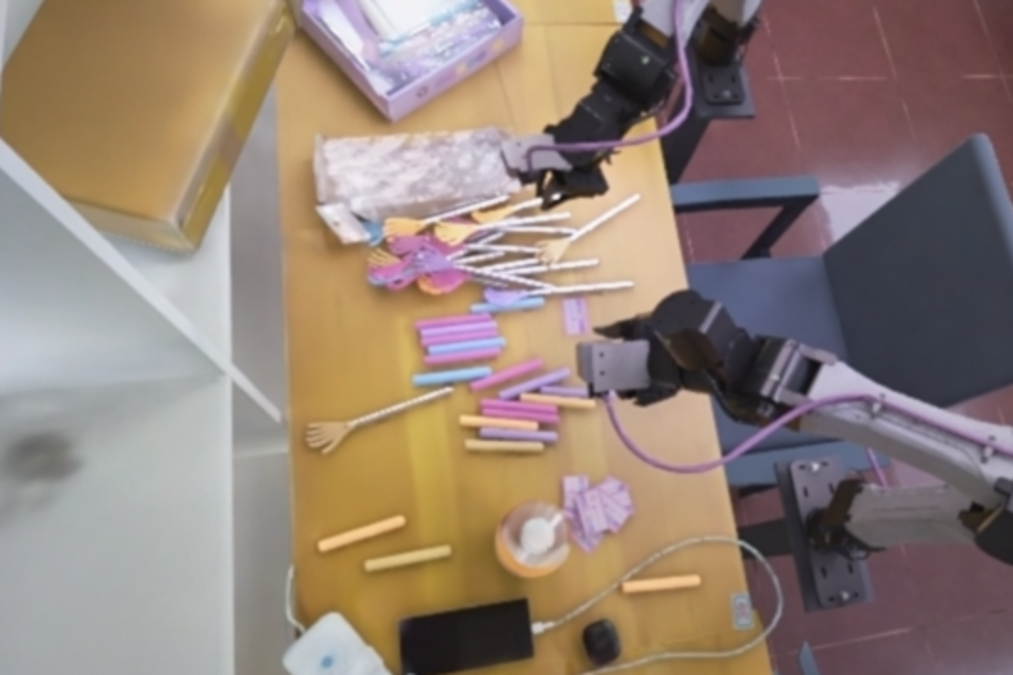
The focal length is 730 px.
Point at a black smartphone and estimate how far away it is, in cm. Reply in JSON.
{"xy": [483, 628], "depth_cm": 93.8}
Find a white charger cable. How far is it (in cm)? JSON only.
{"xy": [534, 628], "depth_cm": 95.1}
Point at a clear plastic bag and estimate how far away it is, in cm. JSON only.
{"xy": [425, 172], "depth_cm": 109.5}
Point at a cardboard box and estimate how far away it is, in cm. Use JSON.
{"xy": [159, 131], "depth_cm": 75.3}
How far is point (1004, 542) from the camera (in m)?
0.652
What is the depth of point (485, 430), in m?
1.013
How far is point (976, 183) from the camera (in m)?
1.163
